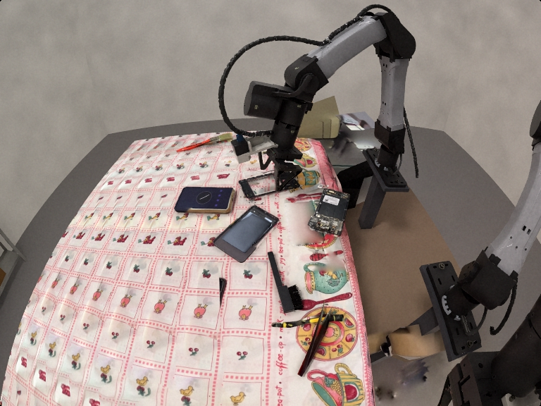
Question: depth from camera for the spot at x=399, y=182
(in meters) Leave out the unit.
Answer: 0.59

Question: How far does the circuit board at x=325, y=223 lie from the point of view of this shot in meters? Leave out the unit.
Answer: 0.50

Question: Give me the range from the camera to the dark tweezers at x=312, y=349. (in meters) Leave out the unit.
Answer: 0.31

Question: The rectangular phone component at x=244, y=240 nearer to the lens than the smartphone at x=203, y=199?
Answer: Yep.

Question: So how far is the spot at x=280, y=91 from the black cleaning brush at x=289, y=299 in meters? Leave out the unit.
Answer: 0.38

